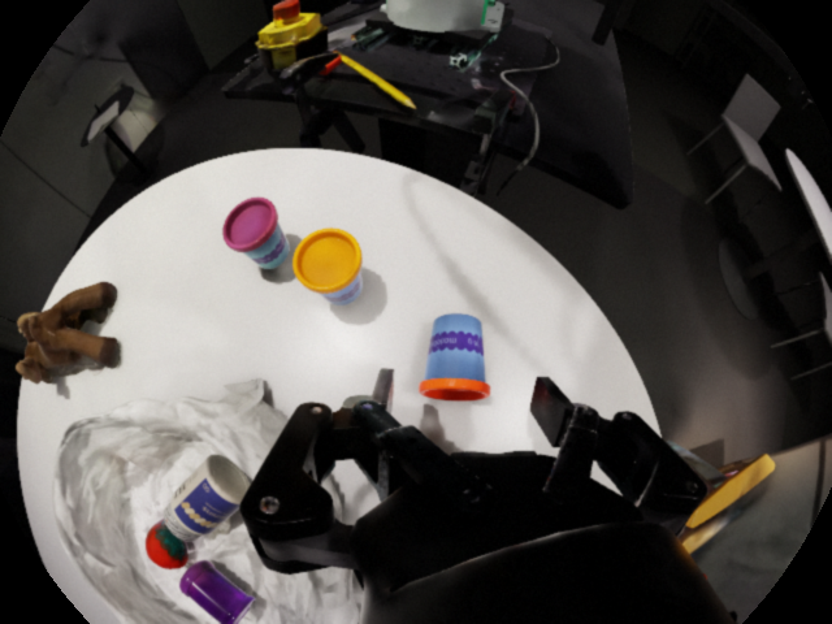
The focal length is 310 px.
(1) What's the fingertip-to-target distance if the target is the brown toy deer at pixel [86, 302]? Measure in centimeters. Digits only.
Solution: 41.0
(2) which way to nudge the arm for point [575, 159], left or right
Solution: right
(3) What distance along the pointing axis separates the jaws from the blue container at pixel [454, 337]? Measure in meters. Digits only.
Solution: 0.047
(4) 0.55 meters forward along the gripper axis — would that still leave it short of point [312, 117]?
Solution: nope
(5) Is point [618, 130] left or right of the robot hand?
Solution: right
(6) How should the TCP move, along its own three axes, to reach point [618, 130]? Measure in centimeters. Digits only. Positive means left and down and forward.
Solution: (-25.0, -24.5, 21.0)
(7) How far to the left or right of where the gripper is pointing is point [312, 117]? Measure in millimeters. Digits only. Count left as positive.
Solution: 164
